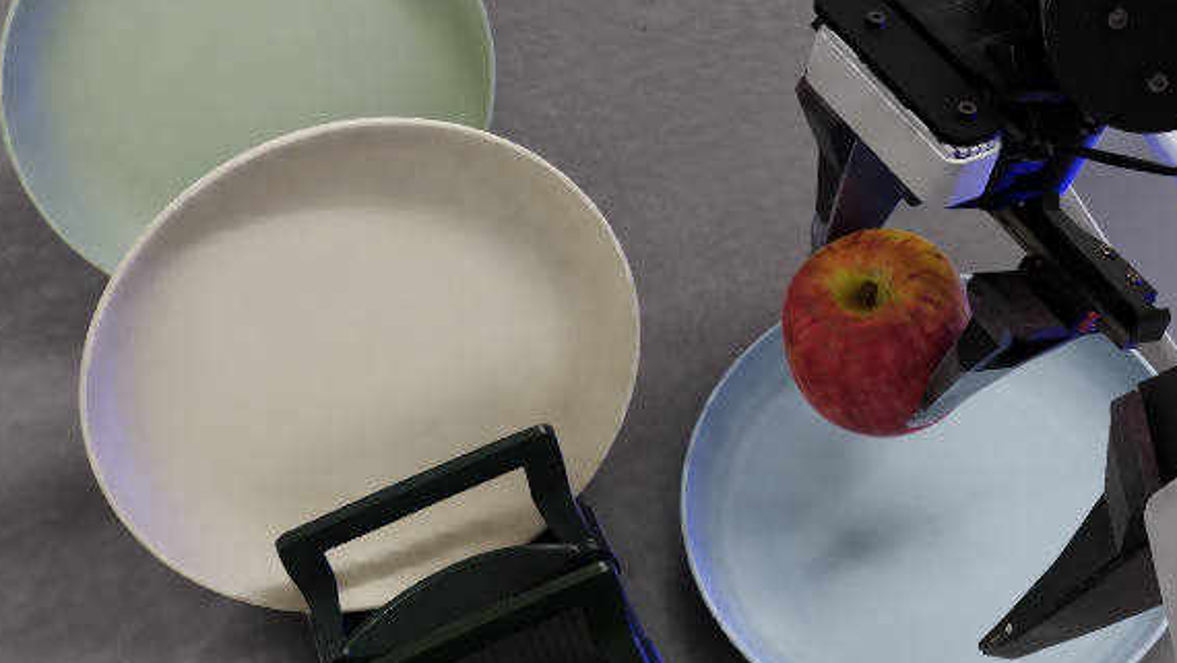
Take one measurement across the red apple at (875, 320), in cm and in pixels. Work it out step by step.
Actual span ≈ 7.3 cm
Edges: (857, 433), (890, 229)
Apparent span = √((890 − 857)² + (433 − 229)²) = 207 px
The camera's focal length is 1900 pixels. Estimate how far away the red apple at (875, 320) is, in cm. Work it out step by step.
Distance from the camera = focal length × actual span ÷ apparent span = 1900 × 7.3 ÷ 207 = 67.0 cm
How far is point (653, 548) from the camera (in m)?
0.733
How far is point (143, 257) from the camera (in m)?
0.633
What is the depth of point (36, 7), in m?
0.734
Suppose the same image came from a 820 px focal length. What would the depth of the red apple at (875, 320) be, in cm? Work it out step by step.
Distance from the camera = focal length × actual span ÷ apparent span = 820 × 7.3 ÷ 207 = 28.9 cm
